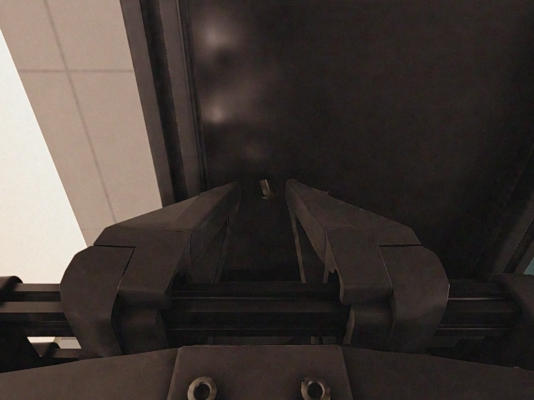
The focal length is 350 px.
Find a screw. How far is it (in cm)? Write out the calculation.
Pixel: (263, 183)
Edge pixels: (266, 177), (269, 198)
Apparent size = sqrt((269 - 266)^2 + (198 - 177)^2) = 21 px
Actual size: about 1.1 cm
Depth = focal length * actual size / apparent size = 350 * 1.1 / 21 = 18.3 cm
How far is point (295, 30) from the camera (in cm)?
13.8
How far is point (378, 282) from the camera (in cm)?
8.1
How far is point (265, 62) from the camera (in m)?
0.145
